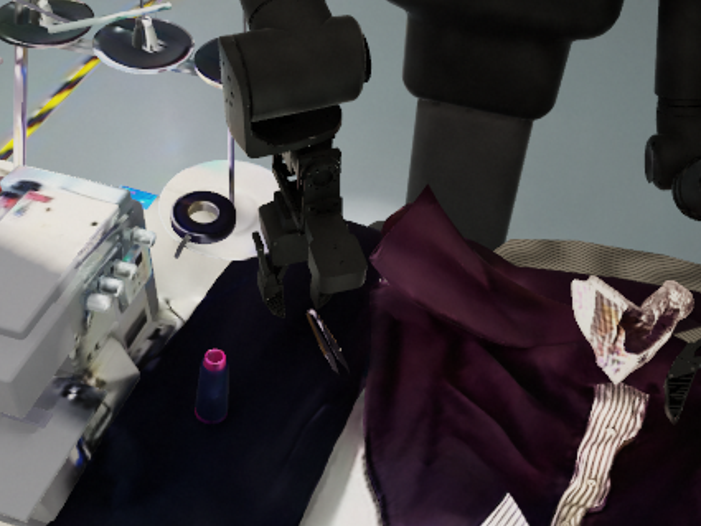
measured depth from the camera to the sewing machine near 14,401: 83.6 centimetres.
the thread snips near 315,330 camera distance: 111.3 centimetres.
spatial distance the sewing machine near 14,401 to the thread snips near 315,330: 40.2 centimetres.
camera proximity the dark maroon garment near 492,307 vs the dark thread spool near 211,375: The dark thread spool.
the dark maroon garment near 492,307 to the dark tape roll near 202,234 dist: 38.3 centimetres.
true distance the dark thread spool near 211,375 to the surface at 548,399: 42.4 centimetres.
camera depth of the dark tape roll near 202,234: 109.8 centimetres.
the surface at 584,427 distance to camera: 105.4 centimetres.
